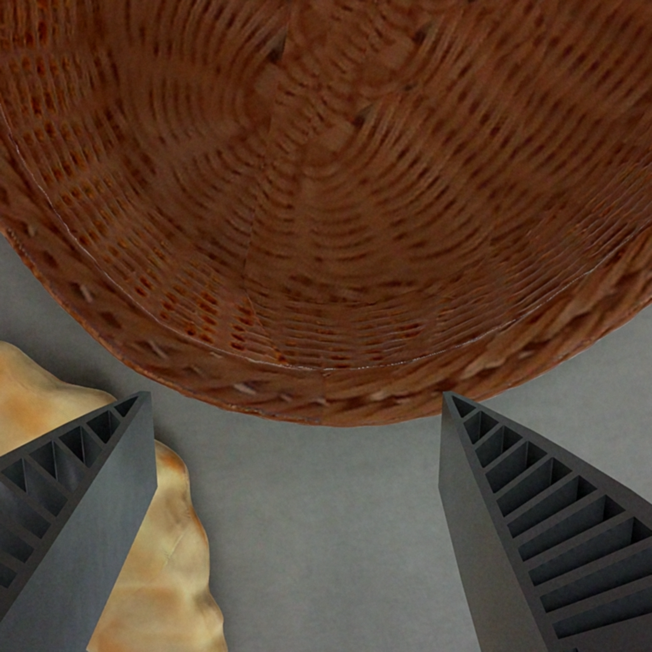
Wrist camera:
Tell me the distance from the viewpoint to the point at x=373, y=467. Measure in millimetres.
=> That's 272mm.
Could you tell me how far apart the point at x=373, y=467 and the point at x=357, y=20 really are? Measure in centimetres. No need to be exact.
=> I get 17cm.
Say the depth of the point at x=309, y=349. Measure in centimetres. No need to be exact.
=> Approximately 23cm.
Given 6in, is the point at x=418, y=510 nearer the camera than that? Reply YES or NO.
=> NO
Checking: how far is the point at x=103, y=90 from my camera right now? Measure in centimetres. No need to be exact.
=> Somewhere near 25cm.
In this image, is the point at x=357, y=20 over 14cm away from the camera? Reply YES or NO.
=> YES
